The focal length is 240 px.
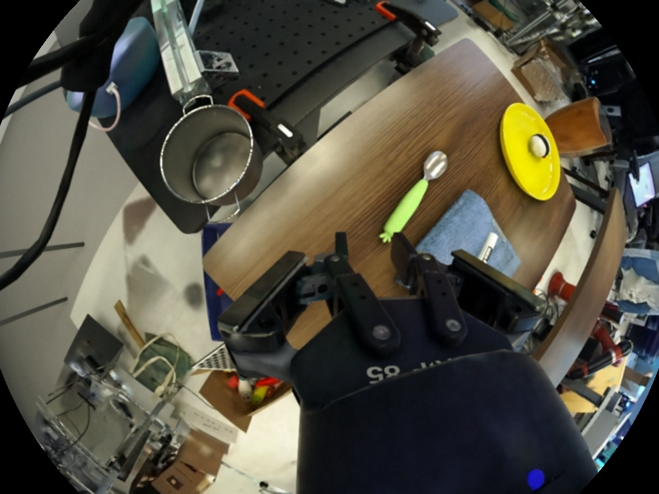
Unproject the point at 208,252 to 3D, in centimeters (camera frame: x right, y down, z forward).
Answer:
(-15.7, 0.7, 28.8)

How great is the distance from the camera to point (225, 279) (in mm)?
293

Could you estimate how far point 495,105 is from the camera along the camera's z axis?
12.14 inches

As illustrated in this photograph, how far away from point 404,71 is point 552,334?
47.6 cm

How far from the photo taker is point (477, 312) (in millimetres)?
107

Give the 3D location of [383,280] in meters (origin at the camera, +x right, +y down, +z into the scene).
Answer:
(0.072, 0.045, 0.313)

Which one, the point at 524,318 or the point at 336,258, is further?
the point at 336,258

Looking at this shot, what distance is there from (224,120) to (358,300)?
0.761ft

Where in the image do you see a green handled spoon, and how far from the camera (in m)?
(436,168), 0.303 m

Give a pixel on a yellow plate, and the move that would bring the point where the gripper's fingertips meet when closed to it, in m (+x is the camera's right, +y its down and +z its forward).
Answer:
(513, 134), offset (0.298, -0.196, 0.138)

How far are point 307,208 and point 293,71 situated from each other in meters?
0.17

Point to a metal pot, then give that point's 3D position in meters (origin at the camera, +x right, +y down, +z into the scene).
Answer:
(208,163), at (-0.140, -0.097, 0.246)

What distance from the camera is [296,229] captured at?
11.68 inches

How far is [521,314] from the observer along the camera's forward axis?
76 mm

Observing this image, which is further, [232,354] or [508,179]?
[508,179]

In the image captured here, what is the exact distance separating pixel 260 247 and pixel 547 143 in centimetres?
51.1

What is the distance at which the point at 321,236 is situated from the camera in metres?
0.30

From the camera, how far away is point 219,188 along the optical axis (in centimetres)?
25.0

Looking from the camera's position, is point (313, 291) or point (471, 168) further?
point (471, 168)

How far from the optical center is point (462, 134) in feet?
1.01
